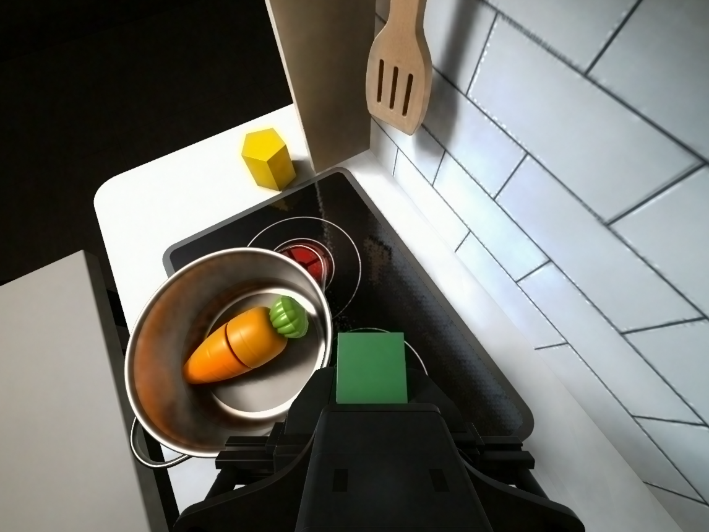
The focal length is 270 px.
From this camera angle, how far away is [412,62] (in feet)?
0.467

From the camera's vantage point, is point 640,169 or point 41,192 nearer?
point 640,169

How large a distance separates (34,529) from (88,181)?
1146 millimetres

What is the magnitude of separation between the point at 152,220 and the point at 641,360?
37.6cm

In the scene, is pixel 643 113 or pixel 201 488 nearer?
pixel 643 113

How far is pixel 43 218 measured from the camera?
956 mm

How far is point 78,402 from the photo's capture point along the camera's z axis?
0.312 meters

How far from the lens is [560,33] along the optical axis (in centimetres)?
10.4

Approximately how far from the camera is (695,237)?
0.095 metres

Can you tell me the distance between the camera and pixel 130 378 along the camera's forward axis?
0.500 ft

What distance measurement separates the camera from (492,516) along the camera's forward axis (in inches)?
2.43

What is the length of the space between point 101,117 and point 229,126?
547mm

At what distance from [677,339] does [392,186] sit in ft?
0.719

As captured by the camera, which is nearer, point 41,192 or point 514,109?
point 514,109

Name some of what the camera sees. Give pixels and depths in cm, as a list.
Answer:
- toy carrot [221, 361]: 16.9 cm
- yellow block [269, 158]: 23.8 cm
- wooden slotted spatula [399, 103]: 16.5 cm

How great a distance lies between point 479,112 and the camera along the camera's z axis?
0.497 feet

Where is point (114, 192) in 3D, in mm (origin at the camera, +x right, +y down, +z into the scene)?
(-241, -73, 279)

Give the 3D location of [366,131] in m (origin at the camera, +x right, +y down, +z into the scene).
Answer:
(0.013, -0.131, 0.270)
